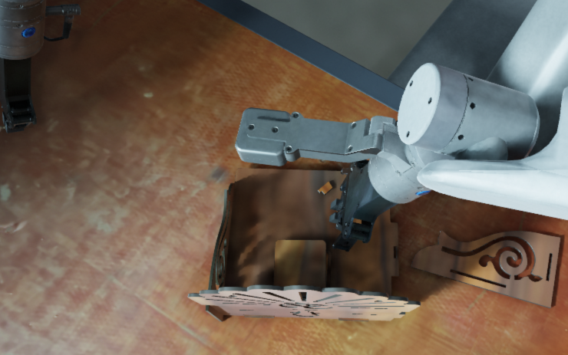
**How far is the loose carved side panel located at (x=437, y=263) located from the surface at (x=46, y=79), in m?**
0.543 metres

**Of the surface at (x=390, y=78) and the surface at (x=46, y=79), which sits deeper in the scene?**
the surface at (x=390, y=78)

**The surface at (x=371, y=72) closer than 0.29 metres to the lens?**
no

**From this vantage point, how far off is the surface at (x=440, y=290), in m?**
0.616 metres

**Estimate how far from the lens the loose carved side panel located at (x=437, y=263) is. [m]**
0.624 metres

